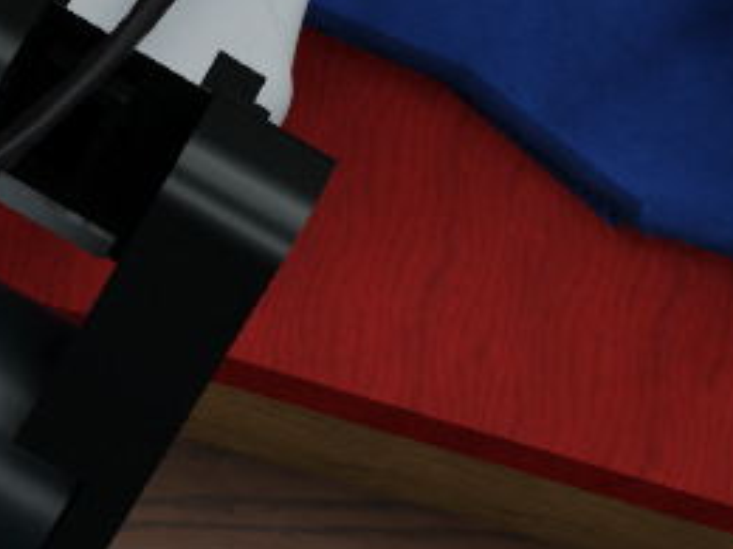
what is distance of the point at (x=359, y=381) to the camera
Somewhere near 40.1 inches.
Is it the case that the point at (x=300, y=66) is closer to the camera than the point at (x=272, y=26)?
no
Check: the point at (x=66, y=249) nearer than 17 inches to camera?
no
